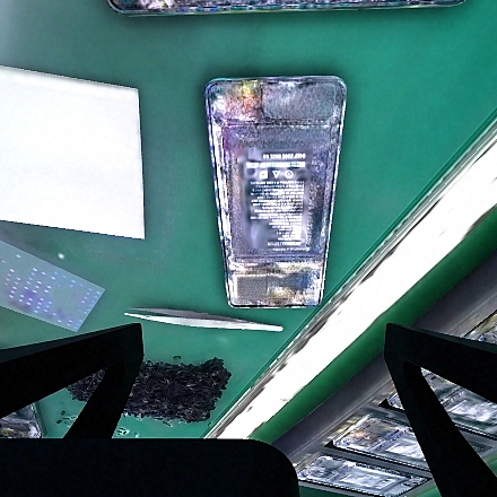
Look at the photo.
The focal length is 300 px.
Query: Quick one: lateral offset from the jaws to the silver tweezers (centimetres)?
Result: left 3.5
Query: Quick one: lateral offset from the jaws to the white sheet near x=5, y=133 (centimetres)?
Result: left 14.8
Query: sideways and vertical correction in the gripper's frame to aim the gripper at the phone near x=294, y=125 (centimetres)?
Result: right 1.6 / up 8.5
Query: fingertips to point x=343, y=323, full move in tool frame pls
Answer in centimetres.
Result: right 6.8 / down 6.7 / forward 13.5
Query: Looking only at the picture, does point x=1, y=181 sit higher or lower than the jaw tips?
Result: higher
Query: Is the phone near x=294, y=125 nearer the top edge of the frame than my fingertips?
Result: yes
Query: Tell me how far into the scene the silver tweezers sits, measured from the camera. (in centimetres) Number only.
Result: 24.7
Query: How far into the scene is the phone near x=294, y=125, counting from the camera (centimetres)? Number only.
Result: 16.3
